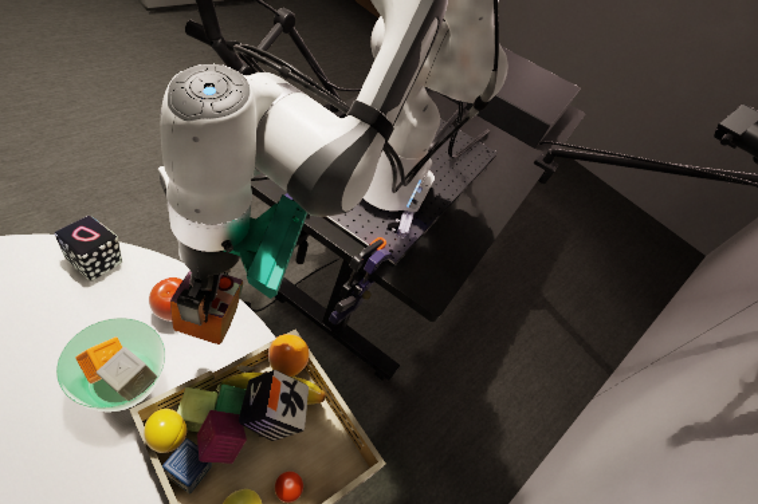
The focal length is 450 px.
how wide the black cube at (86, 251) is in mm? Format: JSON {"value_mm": 105}
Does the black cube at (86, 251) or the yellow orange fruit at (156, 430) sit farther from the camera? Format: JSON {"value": "black cube"}
